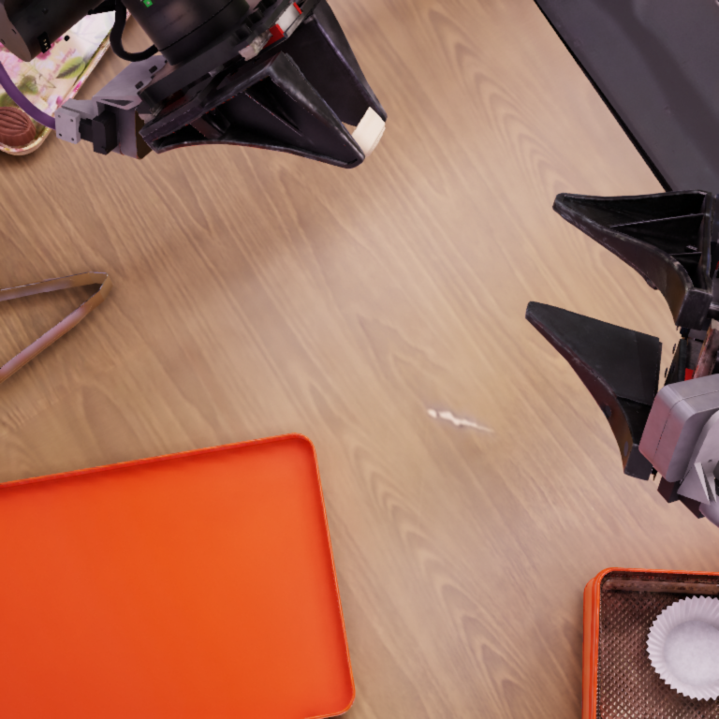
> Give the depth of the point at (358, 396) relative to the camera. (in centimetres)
108.6 cm
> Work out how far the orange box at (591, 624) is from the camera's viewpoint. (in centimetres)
98.9 cm
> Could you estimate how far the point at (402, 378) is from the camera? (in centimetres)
108.9 cm
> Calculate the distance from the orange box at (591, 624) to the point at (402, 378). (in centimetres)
22.9 cm
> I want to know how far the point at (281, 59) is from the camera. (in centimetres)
80.6 cm
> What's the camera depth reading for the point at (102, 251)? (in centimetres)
112.1 cm
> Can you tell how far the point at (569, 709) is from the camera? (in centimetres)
102.3 cm
